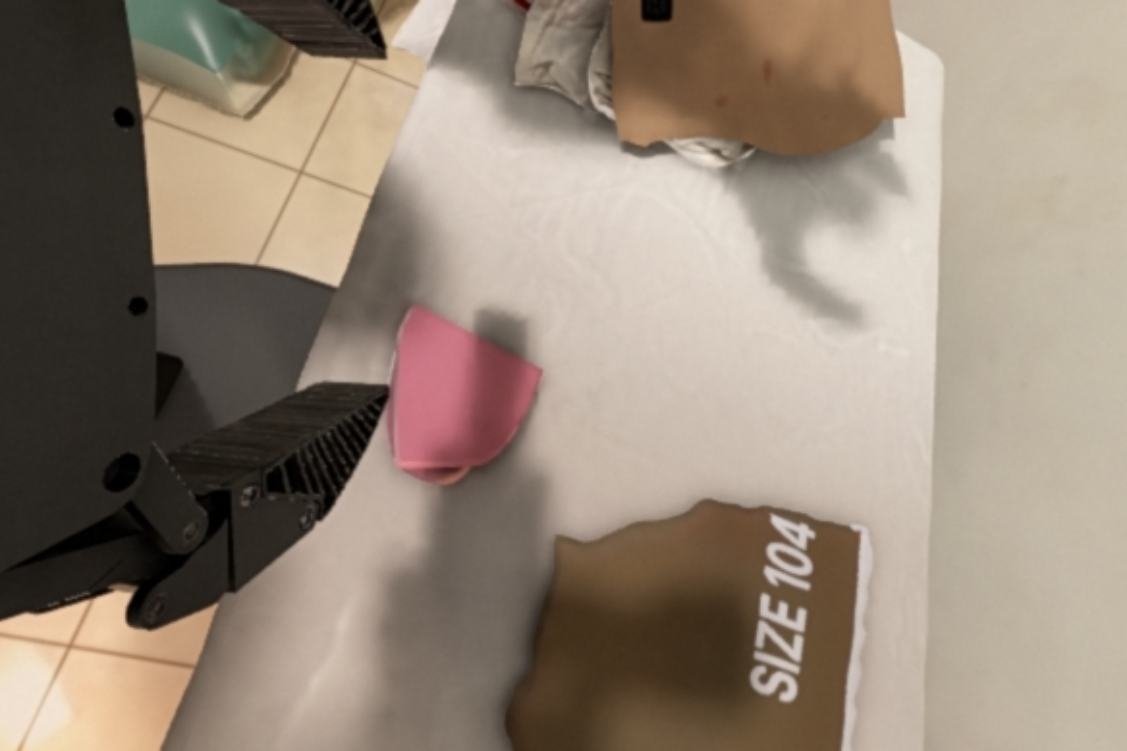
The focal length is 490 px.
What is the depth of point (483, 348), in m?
0.308
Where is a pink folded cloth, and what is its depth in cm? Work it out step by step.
Pixel: (450, 404)
Endpoints: (410, 474), (478, 338)
Size in the image = √((478 − 410)² + (474 − 338)²) = 152 px
Actual size ≈ 8.8 cm
Depth = focal length × actual size / size in the image = 490 × 8.8 / 152 = 28.4 cm
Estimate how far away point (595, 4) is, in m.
0.353
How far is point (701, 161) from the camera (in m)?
0.387
